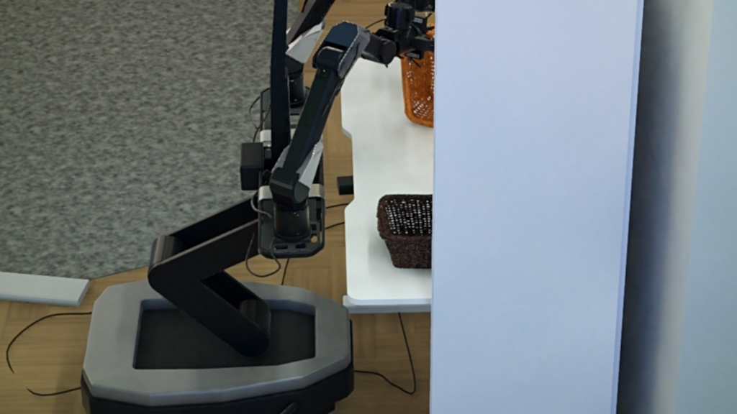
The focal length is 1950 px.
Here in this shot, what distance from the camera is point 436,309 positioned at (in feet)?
14.094

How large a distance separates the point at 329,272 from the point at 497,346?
1533 millimetres

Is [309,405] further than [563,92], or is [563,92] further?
[309,405]

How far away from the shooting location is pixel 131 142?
652.0cm

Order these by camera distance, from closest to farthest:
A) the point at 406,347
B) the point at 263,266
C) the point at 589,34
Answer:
the point at 589,34, the point at 406,347, the point at 263,266

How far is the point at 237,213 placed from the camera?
16.409 feet

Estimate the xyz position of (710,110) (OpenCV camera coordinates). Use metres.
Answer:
(0.675, -0.191, 3.840)

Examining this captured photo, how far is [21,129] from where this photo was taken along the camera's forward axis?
21.675ft

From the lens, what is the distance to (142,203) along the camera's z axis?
6.180m

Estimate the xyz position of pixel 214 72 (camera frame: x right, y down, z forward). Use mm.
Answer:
(-549, -480, 6959)

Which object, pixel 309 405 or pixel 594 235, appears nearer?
pixel 594 235

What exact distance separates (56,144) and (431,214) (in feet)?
7.586

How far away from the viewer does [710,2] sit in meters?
3.745

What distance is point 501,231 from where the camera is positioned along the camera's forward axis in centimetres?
420.4

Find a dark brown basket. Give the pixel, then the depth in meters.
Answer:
(417, 242), 4.374 meters

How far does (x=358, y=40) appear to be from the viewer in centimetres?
451.3

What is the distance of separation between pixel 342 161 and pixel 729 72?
107.50 inches

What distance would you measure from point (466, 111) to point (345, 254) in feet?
6.311
